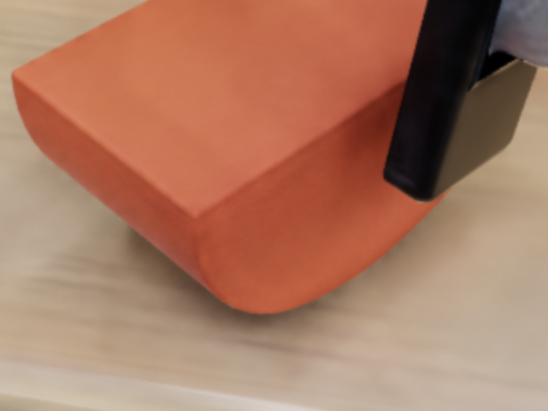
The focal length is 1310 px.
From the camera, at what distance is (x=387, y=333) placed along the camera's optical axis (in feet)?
0.646

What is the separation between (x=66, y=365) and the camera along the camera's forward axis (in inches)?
7.40

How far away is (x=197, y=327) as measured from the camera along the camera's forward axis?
195 millimetres

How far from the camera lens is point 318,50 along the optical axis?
0.182 meters

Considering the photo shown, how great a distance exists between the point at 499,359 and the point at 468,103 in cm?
4.9

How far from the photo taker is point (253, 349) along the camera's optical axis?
0.632 feet

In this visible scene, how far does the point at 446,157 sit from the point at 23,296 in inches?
2.73

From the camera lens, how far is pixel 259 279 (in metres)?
0.179

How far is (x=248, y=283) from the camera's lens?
177 millimetres

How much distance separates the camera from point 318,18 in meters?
0.187

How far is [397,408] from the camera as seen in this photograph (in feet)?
0.615

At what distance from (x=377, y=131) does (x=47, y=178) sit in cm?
6.2

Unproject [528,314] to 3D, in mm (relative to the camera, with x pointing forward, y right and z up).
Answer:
(202, 38, -16)

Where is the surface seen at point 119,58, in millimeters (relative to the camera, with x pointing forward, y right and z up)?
(177, -21, 20)

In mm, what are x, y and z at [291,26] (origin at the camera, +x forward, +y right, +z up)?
(185, 3, 25)
